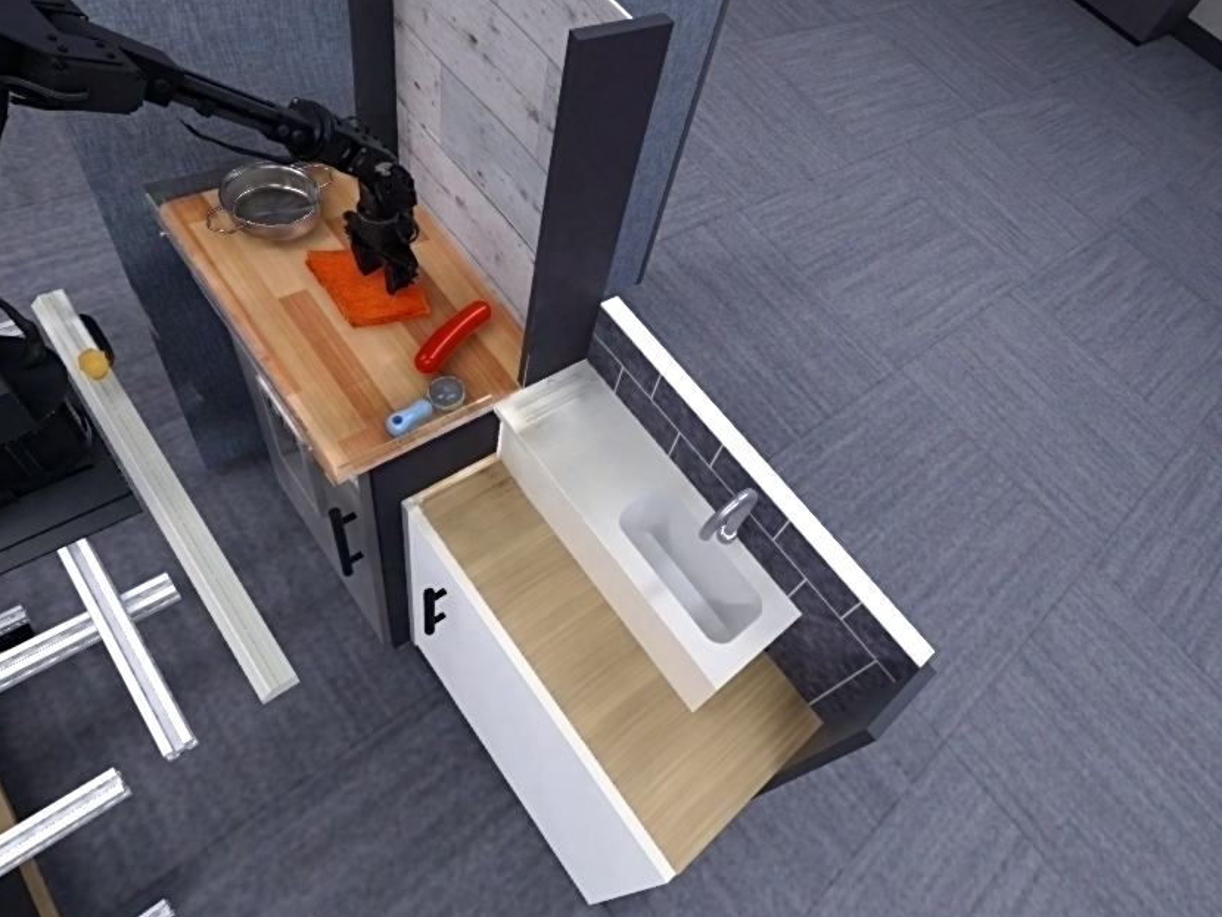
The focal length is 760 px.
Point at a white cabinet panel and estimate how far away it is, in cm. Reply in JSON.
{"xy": [616, 864], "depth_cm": 82.7}
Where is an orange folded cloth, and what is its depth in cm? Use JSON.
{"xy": [336, 273], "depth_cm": 83.4}
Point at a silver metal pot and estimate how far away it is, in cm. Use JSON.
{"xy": [269, 195], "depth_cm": 87.8}
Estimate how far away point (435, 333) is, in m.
0.808
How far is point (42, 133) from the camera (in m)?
1.557
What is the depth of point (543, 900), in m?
1.073
